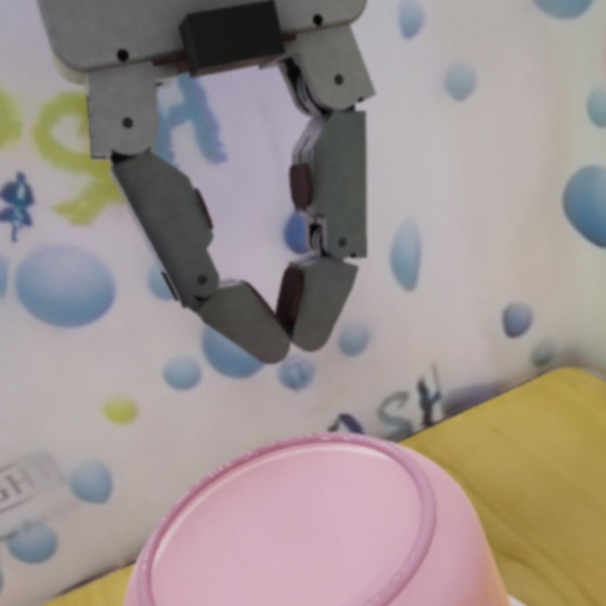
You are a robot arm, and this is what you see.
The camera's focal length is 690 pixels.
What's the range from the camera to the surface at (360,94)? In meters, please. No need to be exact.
Approx. 0.37 m.
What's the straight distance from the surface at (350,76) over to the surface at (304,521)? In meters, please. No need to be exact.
Approx. 0.22 m.
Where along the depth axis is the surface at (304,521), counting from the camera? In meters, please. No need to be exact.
Approx. 0.29 m.
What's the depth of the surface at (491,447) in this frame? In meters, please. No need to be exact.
Approx. 0.57 m.
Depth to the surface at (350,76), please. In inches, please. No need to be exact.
Approx. 14 in.
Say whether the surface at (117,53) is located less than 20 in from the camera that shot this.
Yes.
